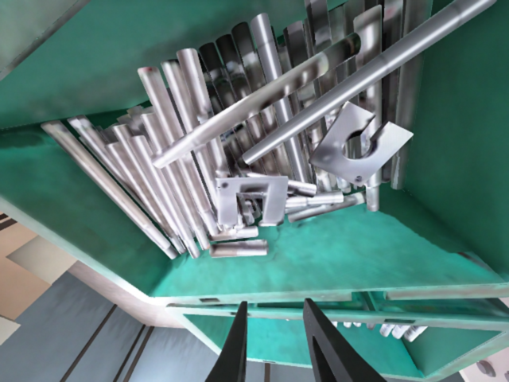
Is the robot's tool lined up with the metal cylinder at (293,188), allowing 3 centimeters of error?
no
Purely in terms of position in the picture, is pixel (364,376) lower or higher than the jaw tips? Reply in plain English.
Pixel (364,376) is lower in the picture.
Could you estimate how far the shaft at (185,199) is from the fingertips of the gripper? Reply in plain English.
roughly 10.3 centimeters
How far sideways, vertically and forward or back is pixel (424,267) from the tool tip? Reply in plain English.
10.6 centimeters right, 0.5 centimeters up and 2.5 centimeters forward, gripper frame.
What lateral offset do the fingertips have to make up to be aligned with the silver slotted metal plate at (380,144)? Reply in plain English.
Probably 7.3 centimeters right.
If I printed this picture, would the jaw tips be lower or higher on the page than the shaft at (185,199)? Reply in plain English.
In the picture, the jaw tips appear lower than the shaft at (185,199).
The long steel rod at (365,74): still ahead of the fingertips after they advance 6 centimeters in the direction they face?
no
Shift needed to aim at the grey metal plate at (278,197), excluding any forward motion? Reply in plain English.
0.8 centimeters right and 4.3 centimeters up to line up with the grey metal plate at (278,197).
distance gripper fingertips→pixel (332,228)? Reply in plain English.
Around 10.0 centimeters to pixel (332,228).
